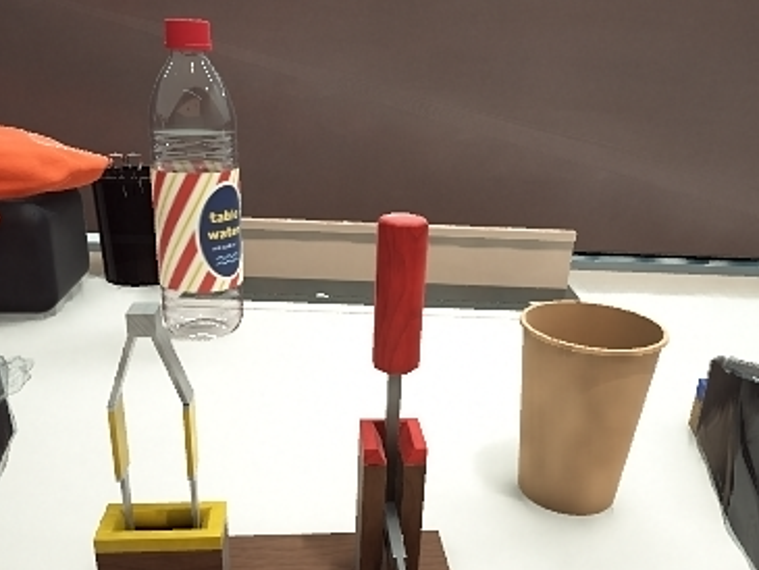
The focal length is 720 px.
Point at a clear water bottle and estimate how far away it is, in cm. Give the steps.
Location: (192, 221)
Edge pixels: (188, 50), (202, 338)
Apparent span = √((202 - 188)² + (338 - 50)²) = 288 px
Real span ≈ 20.6 cm
Depth = focal length · real span / apparent span = 720 · 20.6 / 288 = 51.5 cm
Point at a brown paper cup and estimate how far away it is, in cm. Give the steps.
Location: (570, 454)
Edge pixels: (591, 515), (595, 302)
Apparent span = √((595 - 591)² + (515 - 302)²) = 213 px
Real span ≈ 11.1 cm
Depth = focal length · real span / apparent span = 720 · 11.1 / 213 = 37.5 cm
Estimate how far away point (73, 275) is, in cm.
64.2
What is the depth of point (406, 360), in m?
0.259
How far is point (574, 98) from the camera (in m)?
0.733
